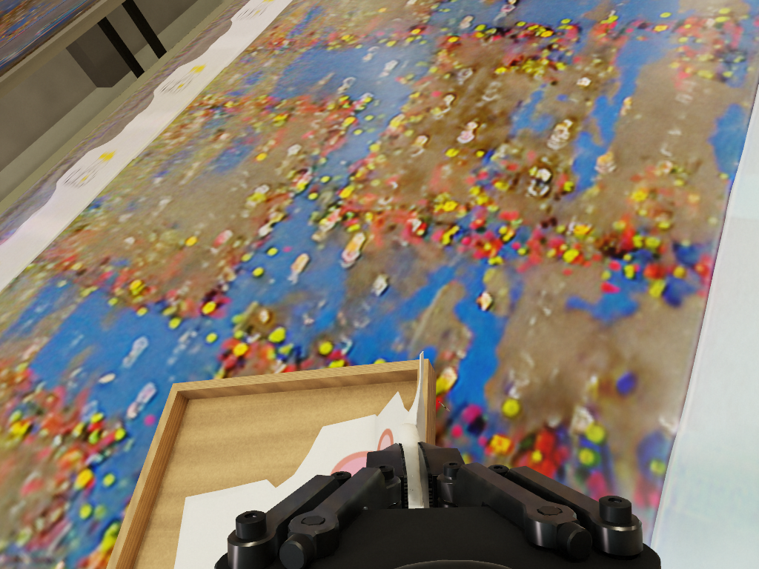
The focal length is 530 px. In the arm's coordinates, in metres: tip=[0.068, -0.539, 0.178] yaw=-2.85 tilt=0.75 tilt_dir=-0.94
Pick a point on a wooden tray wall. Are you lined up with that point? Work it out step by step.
Wooden tray wall: at (282, 378)
Going straight down, the gripper lands at: (471, 535)
Error right in the image ≈ -0.132 m
Error up in the image ≈ 0.126 m
Image right, in the arm's axes = (cos(yaw), sin(yaw)) = (cos(-2.85), sin(-2.85)) = (-0.958, -0.287)
Image up, in the arm's axes = (-sin(yaw), cos(yaw)) = (0.287, -0.958)
Move = error right × image right + error up × image up = -0.132 × (-0.958, -0.287) + 0.126 × (0.287, -0.958) = (0.163, -0.083) m
New position = tip + move = (0.068, -0.539) + (0.163, -0.083) = (0.231, -0.622) m
Distance to move = √(0.163² + (-0.083)²) = 0.183 m
Lined up (within 0.02 m)? 0.183 ≥ 0.02, so no
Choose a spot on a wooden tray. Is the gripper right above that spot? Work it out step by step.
Wooden tray: at (242, 431)
Going straight down, the gripper lands at: (471, 535)
Error right in the image ≈ -0.173 m
Error up in the image ≈ 0.096 m
Image right, in the arm's axes = (cos(yaw), sin(yaw)) = (cos(-2.85), sin(-2.85)) = (-0.958, -0.287)
Image up, in the arm's axes = (-sin(yaw), cos(yaw)) = (0.287, -0.958)
Move = error right × image right + error up × image up = -0.173 × (-0.958, -0.287) + 0.096 × (0.287, -0.958) = (0.193, -0.042) m
New position = tip + move = (0.068, -0.539) + (0.193, -0.042) = (0.261, -0.581) m
Distance to move = √(0.193² + (-0.042)²) = 0.198 m
Lined up (within 0.02 m)? 0.198 ≥ 0.02, so no
